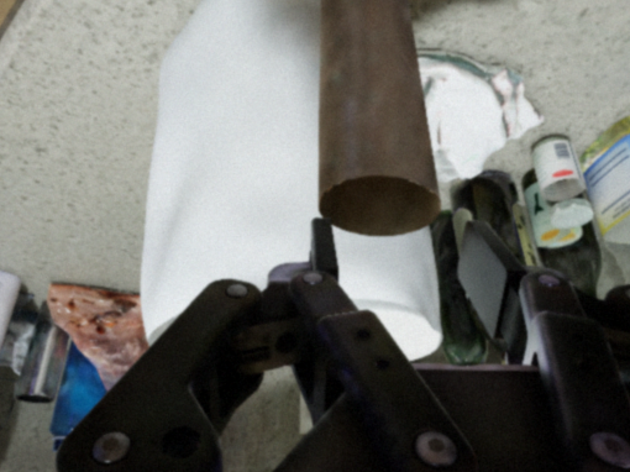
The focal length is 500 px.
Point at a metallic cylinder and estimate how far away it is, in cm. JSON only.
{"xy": [41, 345], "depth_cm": 96.8}
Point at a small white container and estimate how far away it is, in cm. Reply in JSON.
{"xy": [560, 166], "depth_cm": 54.3}
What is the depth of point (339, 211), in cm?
21.0
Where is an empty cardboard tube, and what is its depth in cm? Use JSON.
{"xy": [371, 11], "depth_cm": 22.0}
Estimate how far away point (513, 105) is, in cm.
49.7
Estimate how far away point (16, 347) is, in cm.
103.3
